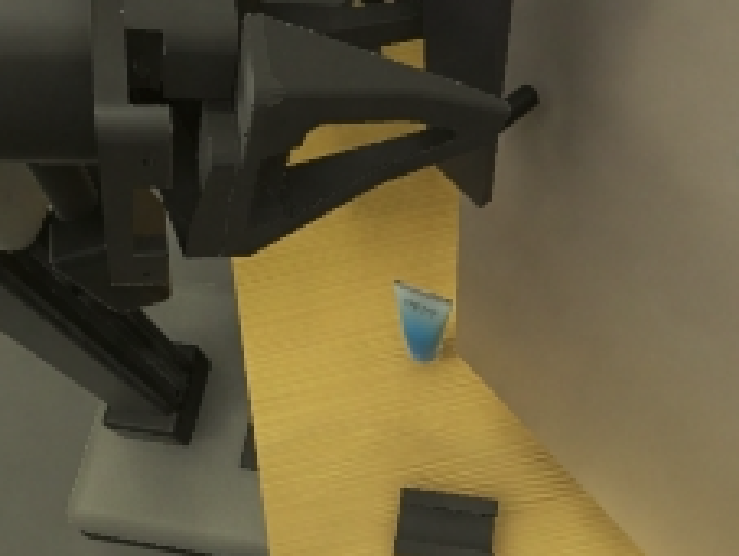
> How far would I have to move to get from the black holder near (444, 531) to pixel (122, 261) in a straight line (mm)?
roughly 532mm
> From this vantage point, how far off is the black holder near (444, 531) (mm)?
roughly 643mm
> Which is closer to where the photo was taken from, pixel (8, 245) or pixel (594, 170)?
pixel (594, 170)
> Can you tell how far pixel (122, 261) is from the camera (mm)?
roughly 176mm
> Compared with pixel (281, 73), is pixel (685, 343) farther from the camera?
yes
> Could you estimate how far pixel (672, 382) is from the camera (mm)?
roughly 312mm
